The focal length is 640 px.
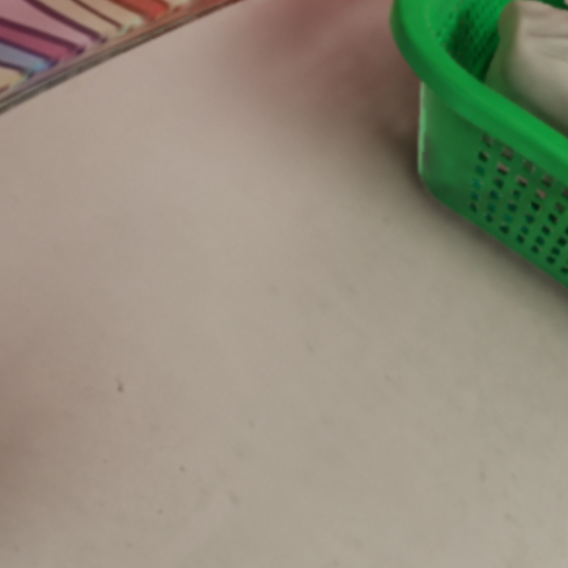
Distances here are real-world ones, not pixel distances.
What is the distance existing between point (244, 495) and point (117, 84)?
9.15 inches

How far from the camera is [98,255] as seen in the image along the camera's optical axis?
0.282 meters

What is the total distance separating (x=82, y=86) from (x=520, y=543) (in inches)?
12.73

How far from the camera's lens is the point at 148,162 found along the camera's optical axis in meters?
0.314

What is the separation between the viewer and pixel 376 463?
258 mm

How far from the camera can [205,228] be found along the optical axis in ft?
0.984

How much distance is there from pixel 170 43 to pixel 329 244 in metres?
0.164

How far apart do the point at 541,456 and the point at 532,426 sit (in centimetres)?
1.5

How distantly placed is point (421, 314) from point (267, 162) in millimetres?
111

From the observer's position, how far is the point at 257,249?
0.983ft

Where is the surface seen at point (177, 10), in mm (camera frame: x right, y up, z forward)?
(-69, 187, 403)

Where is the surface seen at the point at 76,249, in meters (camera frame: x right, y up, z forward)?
(-0.095, 0.016, 0.281)

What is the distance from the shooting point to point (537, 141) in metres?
0.225

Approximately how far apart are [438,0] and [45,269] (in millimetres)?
223

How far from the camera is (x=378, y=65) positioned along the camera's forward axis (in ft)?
1.267

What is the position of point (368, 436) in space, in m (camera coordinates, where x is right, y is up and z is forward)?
(0.037, -0.065, 0.264)

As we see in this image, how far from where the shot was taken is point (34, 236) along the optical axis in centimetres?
28.0

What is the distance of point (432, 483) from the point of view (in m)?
0.258
